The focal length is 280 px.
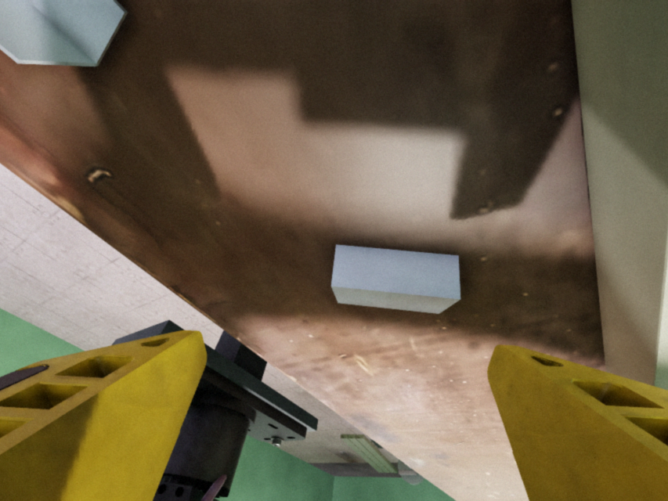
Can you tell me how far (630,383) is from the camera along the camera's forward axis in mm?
66

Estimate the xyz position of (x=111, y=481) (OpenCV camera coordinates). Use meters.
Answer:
(-0.047, 0.049, 0.060)

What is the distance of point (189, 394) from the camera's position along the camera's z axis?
0.289 feet

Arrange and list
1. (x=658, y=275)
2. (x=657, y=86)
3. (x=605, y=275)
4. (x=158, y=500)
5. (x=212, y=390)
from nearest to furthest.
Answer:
(x=657, y=86) → (x=658, y=275) → (x=605, y=275) → (x=158, y=500) → (x=212, y=390)

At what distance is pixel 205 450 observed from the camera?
225mm

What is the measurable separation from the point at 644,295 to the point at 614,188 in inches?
1.49

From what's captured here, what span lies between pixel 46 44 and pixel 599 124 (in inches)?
6.39

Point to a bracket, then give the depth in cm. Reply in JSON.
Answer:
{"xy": [358, 275], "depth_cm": 12.7}

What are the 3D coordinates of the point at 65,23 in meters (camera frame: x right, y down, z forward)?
(-0.081, -0.068, 0.085)

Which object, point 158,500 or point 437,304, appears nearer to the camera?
point 437,304

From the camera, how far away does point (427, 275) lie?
126 mm

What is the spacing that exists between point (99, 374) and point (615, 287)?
17.6 centimetres

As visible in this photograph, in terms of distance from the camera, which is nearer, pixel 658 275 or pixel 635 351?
pixel 658 275

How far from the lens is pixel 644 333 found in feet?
0.340

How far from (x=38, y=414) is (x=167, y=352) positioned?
0.092ft

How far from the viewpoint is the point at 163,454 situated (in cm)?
7.7

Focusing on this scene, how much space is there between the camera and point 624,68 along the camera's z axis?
62 millimetres

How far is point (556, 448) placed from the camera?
0.064 m
